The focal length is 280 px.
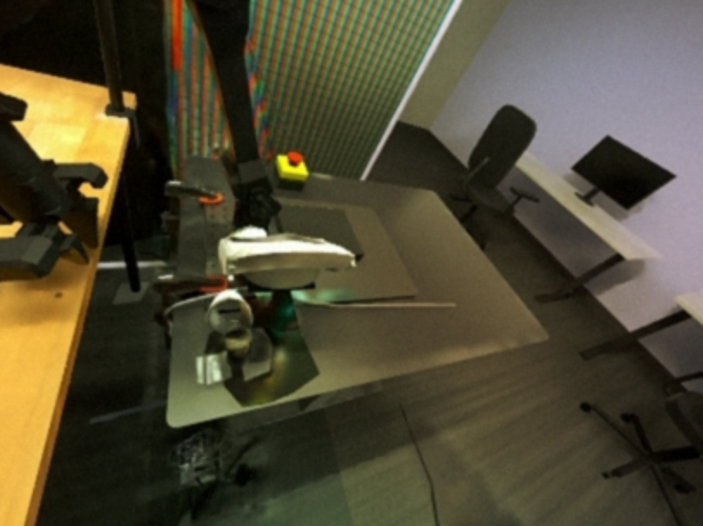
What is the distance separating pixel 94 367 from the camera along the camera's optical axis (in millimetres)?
983

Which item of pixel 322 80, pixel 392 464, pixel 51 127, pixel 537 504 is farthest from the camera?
pixel 537 504

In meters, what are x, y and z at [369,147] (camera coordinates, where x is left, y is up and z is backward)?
(-0.085, 0.622, -1.432)

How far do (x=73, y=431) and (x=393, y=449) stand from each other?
3.870ft

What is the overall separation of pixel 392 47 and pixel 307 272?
3.810ft

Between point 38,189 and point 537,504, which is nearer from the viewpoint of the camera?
point 38,189

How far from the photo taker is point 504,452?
1525 millimetres

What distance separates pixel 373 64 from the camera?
1094mm

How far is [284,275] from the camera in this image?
0.338 meters

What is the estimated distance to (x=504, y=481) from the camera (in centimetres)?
142.8

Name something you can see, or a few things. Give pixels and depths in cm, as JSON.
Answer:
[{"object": "clamp", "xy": [160, 282], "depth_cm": 39.2}]

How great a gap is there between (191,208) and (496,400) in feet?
6.083

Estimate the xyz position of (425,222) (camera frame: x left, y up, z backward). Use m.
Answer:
(-0.237, 0.145, -0.933)

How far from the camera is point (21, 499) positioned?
0.251 m

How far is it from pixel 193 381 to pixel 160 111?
0.896 m

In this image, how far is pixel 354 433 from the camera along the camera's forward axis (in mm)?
1255

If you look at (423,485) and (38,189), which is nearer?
(38,189)

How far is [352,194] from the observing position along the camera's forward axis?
85.5 centimetres
